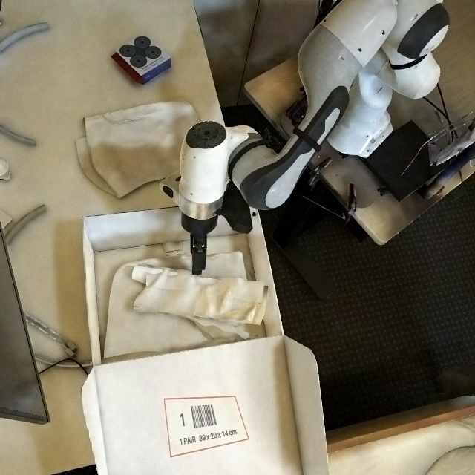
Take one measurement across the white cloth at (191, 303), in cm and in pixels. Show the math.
Actual span ≈ 27.6 cm
Edges: (137, 295), (264, 314)
Span in pixels = √((264 - 137)² + (314 - 295)²) = 128 px
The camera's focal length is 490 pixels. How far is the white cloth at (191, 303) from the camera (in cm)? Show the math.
Depth = focal length · actual span / span in pixels = 490 · 27.6 / 128 = 105.7 cm
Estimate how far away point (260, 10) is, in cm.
202.0
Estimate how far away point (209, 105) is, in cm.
141.0
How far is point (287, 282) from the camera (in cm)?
222.3
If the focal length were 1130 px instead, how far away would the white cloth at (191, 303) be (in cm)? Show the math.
Depth = focal length · actual span / span in pixels = 1130 · 27.6 / 128 = 243.7 cm
